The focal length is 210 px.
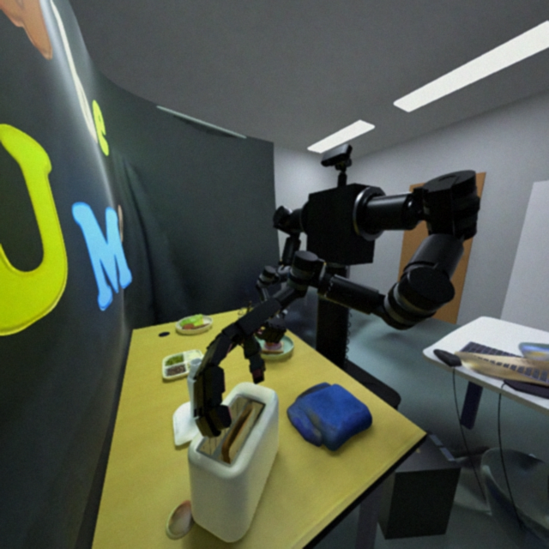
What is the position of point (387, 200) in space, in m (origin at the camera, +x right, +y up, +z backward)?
(0.415, 0.273, -0.764)

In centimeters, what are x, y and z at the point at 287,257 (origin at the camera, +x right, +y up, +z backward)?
(8.8, 11.1, -138.0)

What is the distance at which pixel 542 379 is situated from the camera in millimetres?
769

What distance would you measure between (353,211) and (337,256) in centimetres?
21.1

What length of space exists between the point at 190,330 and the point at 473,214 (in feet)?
4.184

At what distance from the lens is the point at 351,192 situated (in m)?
0.858

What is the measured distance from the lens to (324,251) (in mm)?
1025

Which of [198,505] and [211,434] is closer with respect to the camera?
[211,434]

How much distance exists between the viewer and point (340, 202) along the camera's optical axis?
91.3cm

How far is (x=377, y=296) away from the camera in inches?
21.84

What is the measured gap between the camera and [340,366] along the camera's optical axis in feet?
3.662

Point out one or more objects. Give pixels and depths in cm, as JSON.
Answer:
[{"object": "computer mouse", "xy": [451, 358], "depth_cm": 88.4}, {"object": "keyboard", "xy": [479, 347], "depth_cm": 99.9}, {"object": "blue folded towel", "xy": [327, 419], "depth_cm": 58.3}, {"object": "toast slice", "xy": [238, 438], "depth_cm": 41.5}]

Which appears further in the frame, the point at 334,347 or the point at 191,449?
the point at 334,347

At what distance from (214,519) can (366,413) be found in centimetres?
44.3

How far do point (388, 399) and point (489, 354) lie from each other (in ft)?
1.722

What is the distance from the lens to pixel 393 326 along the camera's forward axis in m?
0.553

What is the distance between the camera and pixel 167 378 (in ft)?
2.662

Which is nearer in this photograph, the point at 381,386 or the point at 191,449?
the point at 191,449
